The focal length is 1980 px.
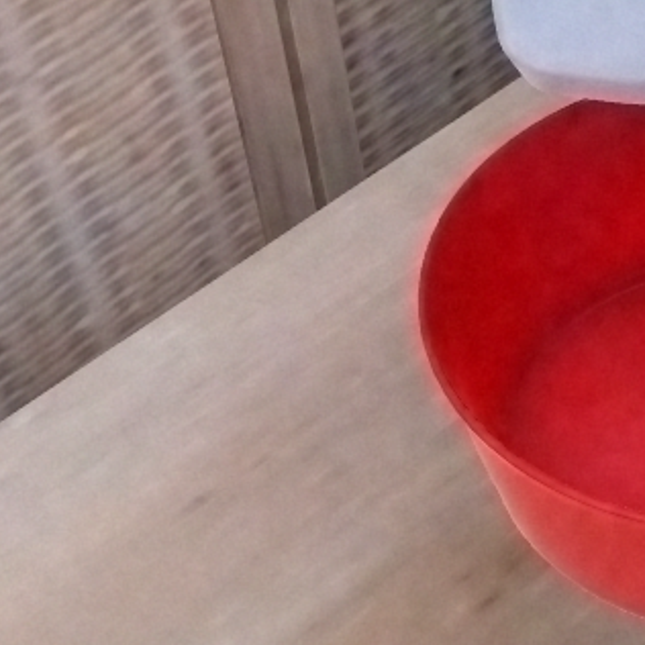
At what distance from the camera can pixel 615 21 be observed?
29.4 centimetres

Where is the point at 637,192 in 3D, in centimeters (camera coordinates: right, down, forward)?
(6.5, -2.7, 41.4)

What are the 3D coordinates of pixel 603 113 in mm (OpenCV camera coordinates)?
(56, -42, 402)

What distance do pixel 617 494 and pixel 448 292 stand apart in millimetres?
52

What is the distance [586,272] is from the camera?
419 millimetres

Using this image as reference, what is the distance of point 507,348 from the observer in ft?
1.335

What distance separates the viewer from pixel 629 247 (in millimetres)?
421

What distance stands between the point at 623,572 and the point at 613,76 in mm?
97

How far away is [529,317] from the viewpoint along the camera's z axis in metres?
0.412

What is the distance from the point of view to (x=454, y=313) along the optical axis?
0.382m

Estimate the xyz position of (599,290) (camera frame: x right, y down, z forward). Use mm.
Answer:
(59, -7, 423)

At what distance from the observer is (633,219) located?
0.417 m

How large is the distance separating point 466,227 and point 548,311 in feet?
0.124

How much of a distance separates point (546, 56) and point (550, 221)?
0.350 ft

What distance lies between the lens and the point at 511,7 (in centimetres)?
30.3

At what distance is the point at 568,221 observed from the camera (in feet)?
1.347
